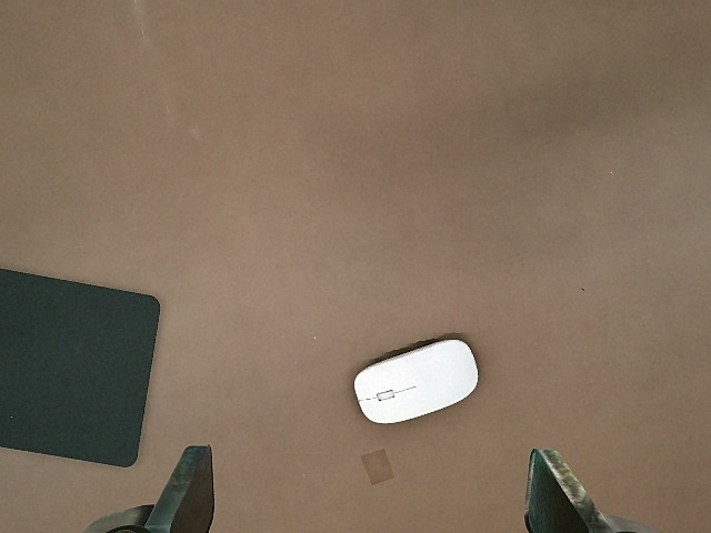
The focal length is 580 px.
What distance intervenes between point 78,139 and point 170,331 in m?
0.189

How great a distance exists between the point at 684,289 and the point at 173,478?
534 mm

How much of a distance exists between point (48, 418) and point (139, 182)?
9.18 inches

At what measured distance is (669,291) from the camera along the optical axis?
1.769 feet

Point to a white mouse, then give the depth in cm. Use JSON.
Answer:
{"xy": [398, 385], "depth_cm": 51.6}

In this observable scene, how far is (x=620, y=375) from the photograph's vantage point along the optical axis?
546 mm

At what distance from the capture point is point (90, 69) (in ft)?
1.659

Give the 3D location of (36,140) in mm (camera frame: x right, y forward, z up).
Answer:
(-282, 510, 111)

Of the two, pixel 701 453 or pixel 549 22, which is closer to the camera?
pixel 549 22

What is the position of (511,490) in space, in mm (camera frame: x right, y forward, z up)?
(149, 554, -214)

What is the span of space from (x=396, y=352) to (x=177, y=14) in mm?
357

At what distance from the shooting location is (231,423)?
54.1cm

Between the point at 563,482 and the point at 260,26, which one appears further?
the point at 260,26

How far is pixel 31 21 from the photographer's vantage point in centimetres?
50.0

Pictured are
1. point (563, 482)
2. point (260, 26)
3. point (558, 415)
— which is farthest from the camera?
point (558, 415)

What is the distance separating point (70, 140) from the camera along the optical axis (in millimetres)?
511

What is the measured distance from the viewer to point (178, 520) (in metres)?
0.125

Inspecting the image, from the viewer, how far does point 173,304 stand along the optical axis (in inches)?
20.79
